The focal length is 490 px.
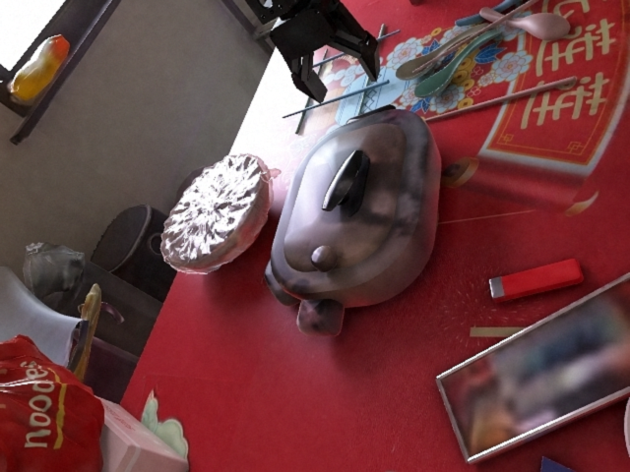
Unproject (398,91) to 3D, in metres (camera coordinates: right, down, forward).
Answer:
(0.130, -0.226, 0.770)

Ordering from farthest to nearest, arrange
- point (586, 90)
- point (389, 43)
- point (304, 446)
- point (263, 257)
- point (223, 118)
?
point (223, 118) > point (389, 43) > point (263, 257) > point (586, 90) > point (304, 446)

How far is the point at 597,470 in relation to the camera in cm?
36.6

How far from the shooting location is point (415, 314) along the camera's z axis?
53.1 cm

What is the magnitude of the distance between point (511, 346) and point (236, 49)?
83.43 inches

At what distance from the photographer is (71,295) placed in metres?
1.133

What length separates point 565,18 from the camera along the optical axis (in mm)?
642

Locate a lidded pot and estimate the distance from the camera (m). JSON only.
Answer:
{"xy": [410, 258], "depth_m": 0.516}

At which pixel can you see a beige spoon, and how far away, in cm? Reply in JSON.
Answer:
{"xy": [408, 67], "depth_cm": 76.6}

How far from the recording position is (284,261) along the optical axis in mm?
606

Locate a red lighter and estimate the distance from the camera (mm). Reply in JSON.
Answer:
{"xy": [541, 282], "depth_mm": 456}

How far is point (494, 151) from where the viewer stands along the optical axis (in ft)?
1.934

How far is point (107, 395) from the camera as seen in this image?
89.3 centimetres

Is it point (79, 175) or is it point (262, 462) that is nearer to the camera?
point (262, 462)

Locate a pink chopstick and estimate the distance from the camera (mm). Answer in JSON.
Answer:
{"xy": [499, 100], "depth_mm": 624}

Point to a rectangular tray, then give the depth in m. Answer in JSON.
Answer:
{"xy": [526, 405], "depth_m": 0.405}

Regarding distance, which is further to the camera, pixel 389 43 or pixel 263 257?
pixel 389 43

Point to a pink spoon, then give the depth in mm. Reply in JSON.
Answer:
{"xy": [534, 22], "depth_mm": 644}

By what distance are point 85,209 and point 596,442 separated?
151.0 cm

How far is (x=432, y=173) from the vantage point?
0.571 m

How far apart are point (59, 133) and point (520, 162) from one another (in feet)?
4.643

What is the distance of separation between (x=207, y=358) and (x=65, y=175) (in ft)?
3.537

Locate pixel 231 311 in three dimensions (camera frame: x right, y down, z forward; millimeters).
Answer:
(-122, 110, 718)
